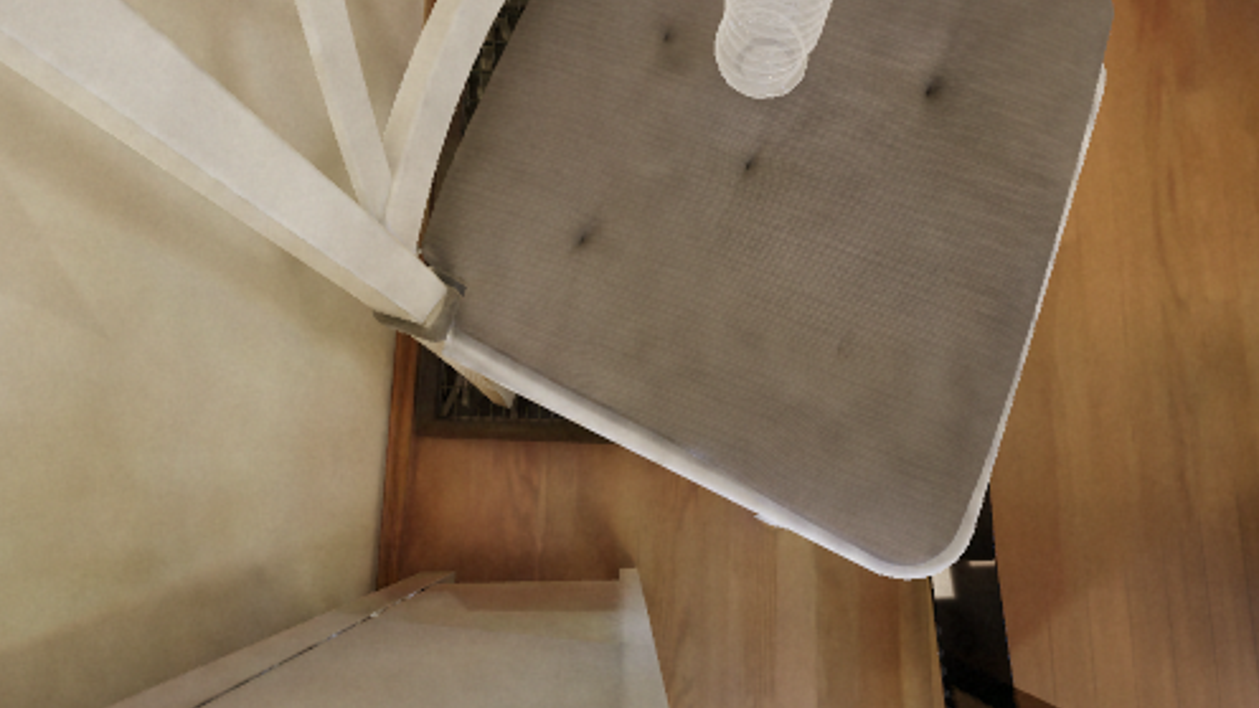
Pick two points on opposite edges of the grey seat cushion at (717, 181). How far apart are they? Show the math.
True size ~ 40.5 cm
Edges: (480, 102), (1040, 288)
Apparent size = sqrt((1040 - 480)**2 + (288 - 102)**2) = 590 px
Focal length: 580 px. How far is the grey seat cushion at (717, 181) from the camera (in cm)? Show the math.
Depth = focal length * true size / apparent size = 580 * 40.5 / 590 = 39.8 cm
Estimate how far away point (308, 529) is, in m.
0.638
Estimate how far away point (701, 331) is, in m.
0.385
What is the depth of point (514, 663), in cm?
40.0
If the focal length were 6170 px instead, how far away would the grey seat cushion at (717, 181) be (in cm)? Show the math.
Depth = focal length * true size / apparent size = 6170 * 40.5 / 590 = 423.5 cm
